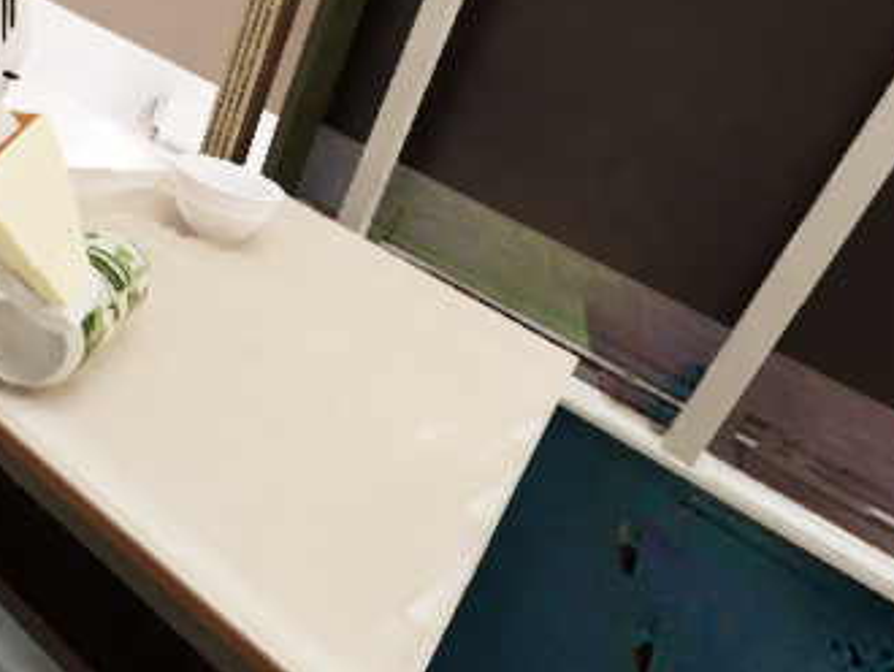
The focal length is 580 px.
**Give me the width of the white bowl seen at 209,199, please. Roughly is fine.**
11 cm

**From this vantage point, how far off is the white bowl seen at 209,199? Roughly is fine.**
61 cm

